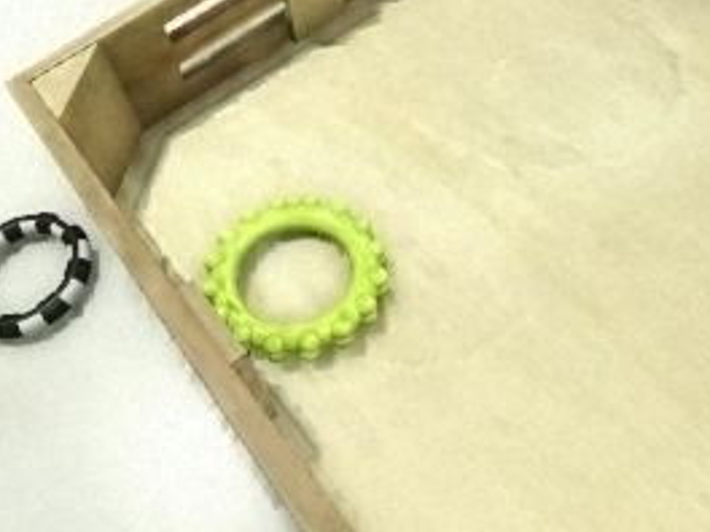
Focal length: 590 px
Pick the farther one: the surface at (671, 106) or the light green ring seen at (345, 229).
the surface at (671, 106)
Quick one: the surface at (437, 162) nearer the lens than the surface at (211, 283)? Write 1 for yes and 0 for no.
0
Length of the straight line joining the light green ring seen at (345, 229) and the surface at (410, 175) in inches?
1.6 in
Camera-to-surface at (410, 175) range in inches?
9.6 in
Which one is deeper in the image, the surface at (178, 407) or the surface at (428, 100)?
the surface at (428, 100)
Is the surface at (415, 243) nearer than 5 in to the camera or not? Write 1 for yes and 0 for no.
0
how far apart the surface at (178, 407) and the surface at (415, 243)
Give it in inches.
4.1 in
